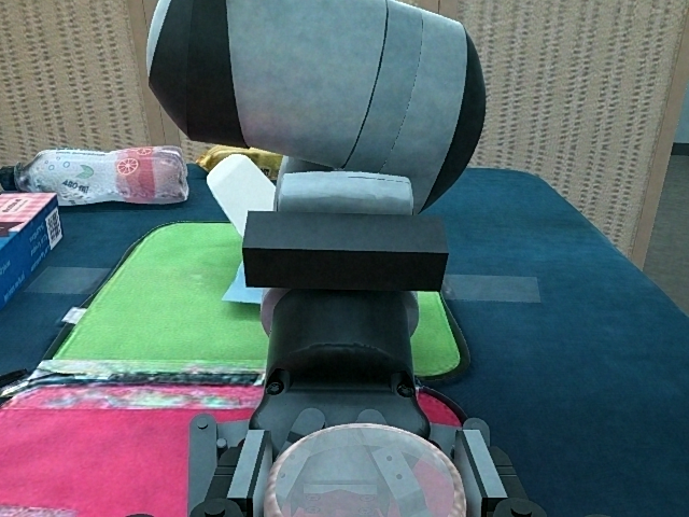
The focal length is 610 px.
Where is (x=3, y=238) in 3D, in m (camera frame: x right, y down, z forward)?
(-0.285, -0.017, 0.515)

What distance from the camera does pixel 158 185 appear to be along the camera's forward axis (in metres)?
0.708

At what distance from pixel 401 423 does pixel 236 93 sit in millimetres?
175

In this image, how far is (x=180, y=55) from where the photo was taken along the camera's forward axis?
28.7 centimetres

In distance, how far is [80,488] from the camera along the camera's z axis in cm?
32.2

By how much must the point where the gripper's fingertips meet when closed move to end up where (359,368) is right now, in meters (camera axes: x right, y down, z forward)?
(0.001, -0.012, 0.095)

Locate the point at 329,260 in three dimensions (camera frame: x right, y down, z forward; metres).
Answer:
(-0.006, 0.001, 0.271)

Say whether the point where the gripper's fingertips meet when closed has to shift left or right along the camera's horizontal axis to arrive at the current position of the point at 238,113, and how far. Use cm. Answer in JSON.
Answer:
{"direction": "left", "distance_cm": 5.9}

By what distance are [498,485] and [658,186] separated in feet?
4.134

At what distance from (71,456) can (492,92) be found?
0.997 meters

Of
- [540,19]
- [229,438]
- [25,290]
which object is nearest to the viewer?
[229,438]

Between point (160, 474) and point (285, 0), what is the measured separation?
0.253 meters

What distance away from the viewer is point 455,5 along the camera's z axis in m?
1.068

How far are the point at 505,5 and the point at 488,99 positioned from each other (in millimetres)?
162

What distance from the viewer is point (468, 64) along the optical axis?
1.031ft

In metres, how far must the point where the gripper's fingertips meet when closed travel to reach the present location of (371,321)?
0.108

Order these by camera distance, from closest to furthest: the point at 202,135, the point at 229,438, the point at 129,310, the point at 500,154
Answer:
the point at 229,438, the point at 202,135, the point at 129,310, the point at 500,154

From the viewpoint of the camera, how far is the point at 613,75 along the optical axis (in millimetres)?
1153

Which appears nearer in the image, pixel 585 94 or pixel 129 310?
pixel 129 310

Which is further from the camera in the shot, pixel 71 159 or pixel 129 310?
pixel 71 159

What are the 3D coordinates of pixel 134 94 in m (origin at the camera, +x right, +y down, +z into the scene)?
(-0.414, -0.323, 1.209)

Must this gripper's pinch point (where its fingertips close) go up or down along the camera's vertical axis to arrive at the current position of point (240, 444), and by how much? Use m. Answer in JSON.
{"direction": "down", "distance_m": 0.022}

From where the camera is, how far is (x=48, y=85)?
1206mm

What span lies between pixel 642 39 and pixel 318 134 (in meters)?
1.047

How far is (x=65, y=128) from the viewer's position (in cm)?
124.1

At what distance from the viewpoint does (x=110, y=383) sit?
40.5cm

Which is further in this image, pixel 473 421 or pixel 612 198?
pixel 612 198
